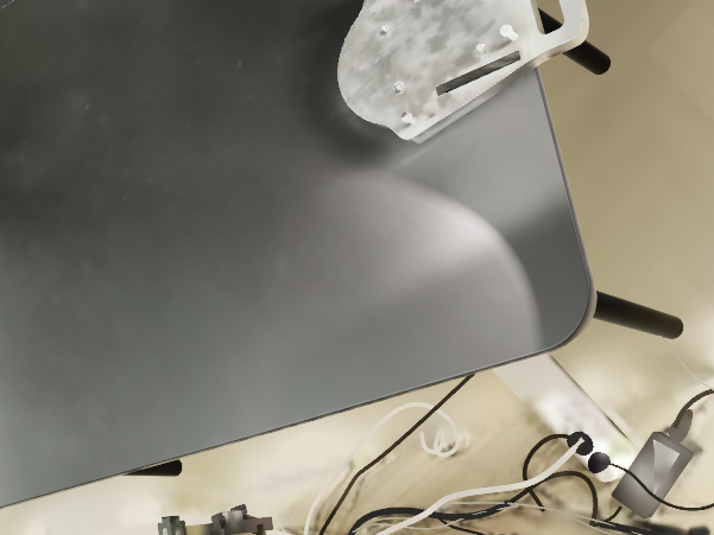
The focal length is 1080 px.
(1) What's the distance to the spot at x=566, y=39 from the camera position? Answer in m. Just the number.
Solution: 1.07
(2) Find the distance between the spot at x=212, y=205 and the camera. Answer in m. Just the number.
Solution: 1.31
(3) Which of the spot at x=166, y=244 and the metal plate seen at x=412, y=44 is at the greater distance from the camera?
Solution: spot at x=166, y=244
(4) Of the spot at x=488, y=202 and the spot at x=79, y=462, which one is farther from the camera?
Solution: spot at x=79, y=462
